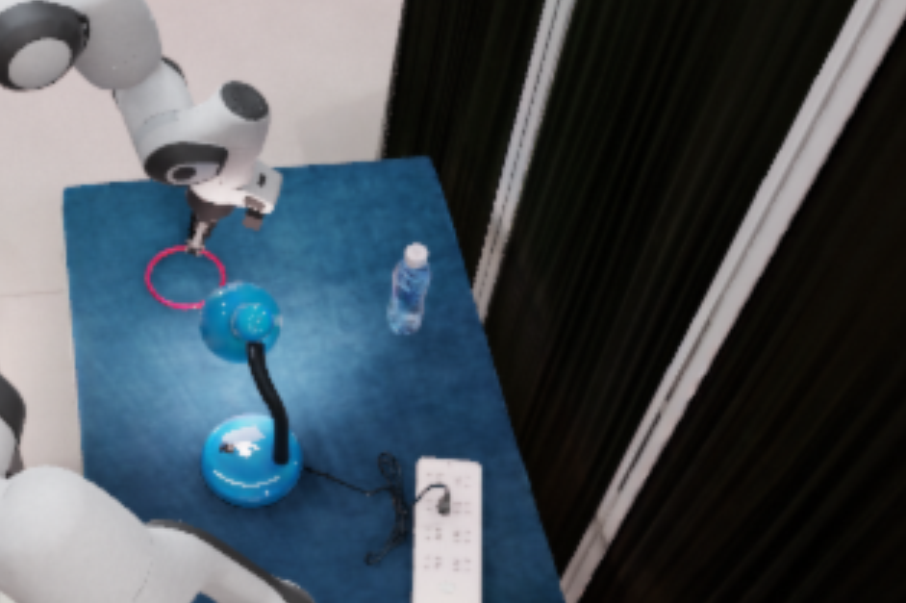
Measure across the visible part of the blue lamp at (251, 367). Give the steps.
True size: about 30.4 cm
Edges: (251, 283), (251, 507)
Apparent size = 507 - 283 = 224 px
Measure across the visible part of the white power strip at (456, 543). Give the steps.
True size: about 9.2 cm
Edges: (412, 543), (481, 543)
Apparent size = 481 - 412 = 69 px
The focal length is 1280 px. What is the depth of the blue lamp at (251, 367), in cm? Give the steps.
Depth = focal length * true size / apparent size = 1280 * 30.4 / 224 = 173.7 cm
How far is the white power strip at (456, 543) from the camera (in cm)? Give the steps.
Depth = focal length * true size / apparent size = 1280 * 9.2 / 69 = 170.7 cm
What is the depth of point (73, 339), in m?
1.851
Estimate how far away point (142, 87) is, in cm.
169.0
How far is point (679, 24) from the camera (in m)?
1.554
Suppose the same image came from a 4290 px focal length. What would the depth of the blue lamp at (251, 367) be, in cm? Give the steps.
Depth = focal length * true size / apparent size = 4290 * 30.4 / 224 = 582.2 cm
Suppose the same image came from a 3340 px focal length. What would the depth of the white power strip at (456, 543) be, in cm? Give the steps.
Depth = focal length * true size / apparent size = 3340 * 9.2 / 69 = 445.3 cm
